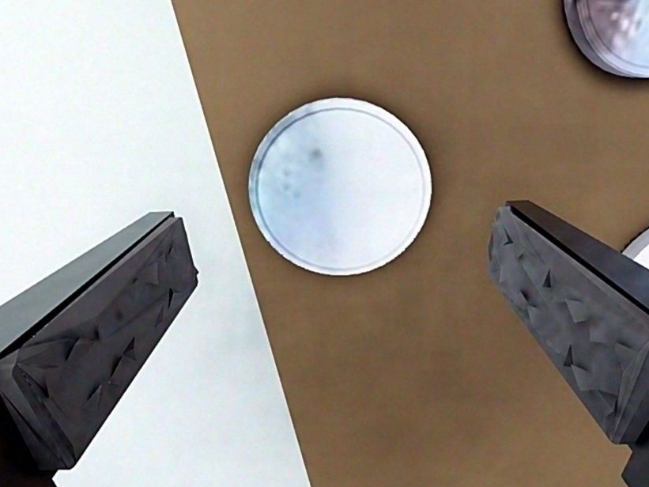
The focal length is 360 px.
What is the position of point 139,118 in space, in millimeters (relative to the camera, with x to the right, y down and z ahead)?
(-48, -33, 98)

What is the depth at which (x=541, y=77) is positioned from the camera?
88 millimetres

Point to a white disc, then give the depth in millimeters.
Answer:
(357, 191), 97 millimeters

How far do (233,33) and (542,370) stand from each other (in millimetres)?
152

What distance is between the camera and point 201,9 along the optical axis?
0.085 meters

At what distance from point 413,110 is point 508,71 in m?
0.026

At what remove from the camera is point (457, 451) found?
0.153 m

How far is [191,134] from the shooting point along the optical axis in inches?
3.89

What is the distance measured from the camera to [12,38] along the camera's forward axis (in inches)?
3.58

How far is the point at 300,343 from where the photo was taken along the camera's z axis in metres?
0.128

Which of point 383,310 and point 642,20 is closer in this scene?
point 642,20

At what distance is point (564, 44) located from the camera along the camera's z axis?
0.084 metres

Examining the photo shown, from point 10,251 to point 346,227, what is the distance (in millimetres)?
103

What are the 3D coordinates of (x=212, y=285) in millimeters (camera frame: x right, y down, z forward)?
(-36, 13, 120)

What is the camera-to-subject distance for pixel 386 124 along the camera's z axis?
0.292 ft

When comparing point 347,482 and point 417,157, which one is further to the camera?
point 347,482

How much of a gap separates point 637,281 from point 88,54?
4.66 inches

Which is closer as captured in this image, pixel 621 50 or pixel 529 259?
pixel 529 259
